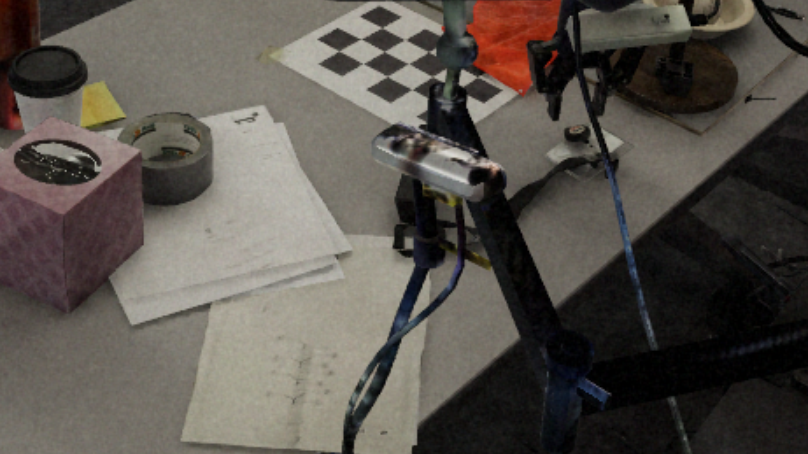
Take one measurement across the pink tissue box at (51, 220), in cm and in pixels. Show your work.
Physical size: about 17.0 cm
Edge pixels: (20, 292), (91, 131)
Apparent size = sqrt((91 - 20)^2 + (292 - 131)^2) = 176 px
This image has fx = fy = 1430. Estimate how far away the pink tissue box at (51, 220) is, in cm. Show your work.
Distance = focal length * physical size / apparent size = 1430 * 17.0 / 176 = 138.1 cm
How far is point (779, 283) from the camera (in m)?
2.478
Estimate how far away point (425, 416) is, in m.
1.334
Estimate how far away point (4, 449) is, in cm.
124.7
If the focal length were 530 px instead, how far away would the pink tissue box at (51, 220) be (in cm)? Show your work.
Distance = focal length * physical size / apparent size = 530 * 17.0 / 176 = 51.2 cm
